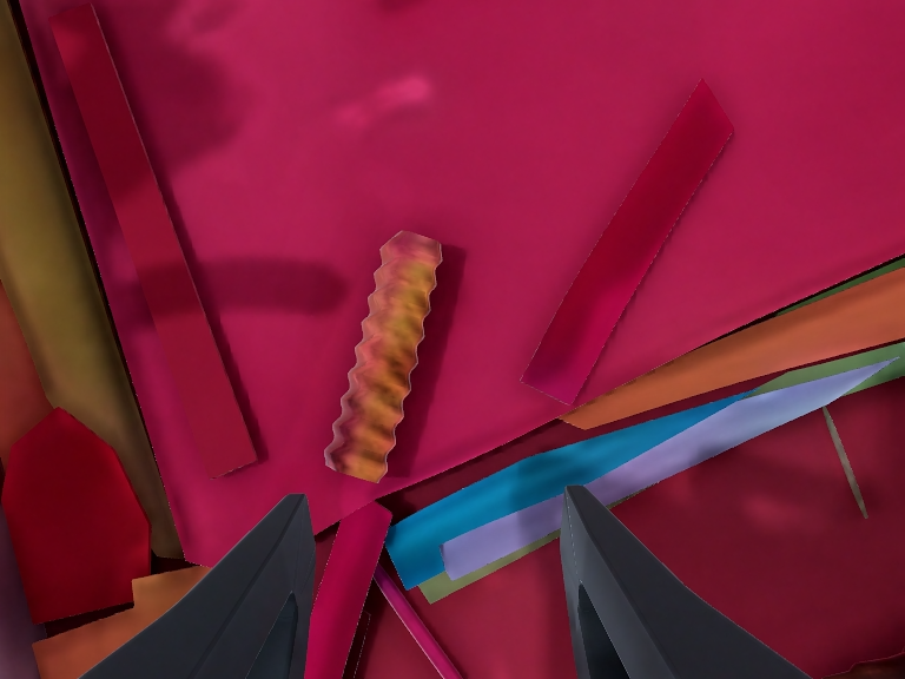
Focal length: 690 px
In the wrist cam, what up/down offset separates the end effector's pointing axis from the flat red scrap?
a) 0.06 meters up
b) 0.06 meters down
b) 0.06 meters down
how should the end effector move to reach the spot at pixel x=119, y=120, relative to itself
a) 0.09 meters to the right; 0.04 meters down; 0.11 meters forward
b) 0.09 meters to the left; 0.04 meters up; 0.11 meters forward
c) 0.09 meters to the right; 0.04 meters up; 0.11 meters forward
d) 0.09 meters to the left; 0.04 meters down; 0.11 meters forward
b) 0.09 meters to the left; 0.04 meters up; 0.11 meters forward
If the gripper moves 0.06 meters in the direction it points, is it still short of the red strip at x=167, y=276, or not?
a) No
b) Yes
b) Yes
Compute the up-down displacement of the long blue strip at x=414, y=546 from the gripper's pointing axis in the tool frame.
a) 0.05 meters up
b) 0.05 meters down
b) 0.05 meters down
